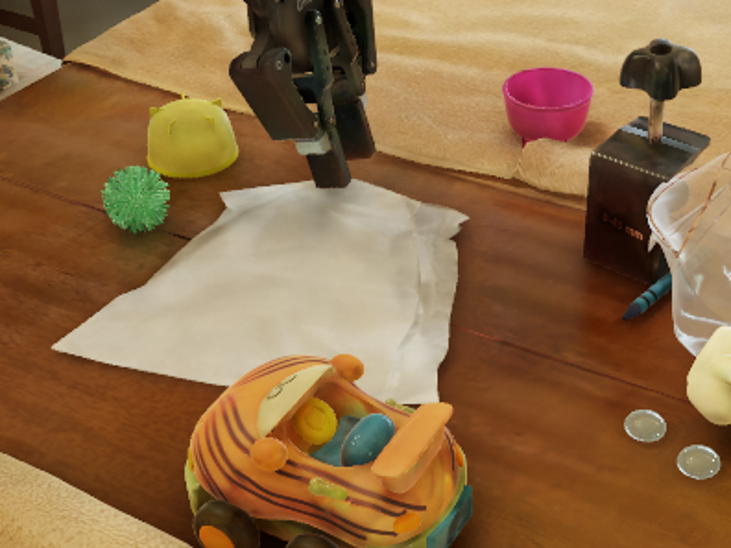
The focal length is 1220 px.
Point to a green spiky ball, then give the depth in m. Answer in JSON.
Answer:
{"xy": [128, 200], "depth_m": 0.719}

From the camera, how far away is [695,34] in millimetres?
932

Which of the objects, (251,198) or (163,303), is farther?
(251,198)

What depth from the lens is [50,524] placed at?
52.5 centimetres

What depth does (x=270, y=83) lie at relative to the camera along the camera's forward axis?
0.65 m

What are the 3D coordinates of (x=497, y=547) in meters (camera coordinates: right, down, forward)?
(0.056, 0.117, 0.518)

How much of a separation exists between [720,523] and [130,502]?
0.26m

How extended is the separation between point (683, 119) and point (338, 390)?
15.63 inches

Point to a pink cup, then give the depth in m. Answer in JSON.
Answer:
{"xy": [534, 91], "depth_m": 0.817}

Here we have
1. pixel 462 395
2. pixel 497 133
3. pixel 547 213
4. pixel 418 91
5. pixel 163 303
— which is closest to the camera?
pixel 462 395

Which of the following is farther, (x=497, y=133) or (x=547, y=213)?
(x=497, y=133)

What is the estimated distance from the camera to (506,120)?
0.82 m

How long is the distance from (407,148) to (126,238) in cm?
19.1

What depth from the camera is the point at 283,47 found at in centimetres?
66.9

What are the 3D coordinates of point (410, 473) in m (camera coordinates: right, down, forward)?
(0.018, 0.078, 0.478)

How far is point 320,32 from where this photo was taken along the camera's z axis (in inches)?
26.82

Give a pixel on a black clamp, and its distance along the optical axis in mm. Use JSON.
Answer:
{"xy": [641, 161], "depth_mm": 641}

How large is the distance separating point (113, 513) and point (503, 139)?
0.39m

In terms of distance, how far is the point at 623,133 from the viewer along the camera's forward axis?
66.4cm

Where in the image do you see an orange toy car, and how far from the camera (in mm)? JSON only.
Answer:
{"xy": [392, 486], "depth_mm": 478}

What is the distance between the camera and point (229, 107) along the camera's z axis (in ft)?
2.82
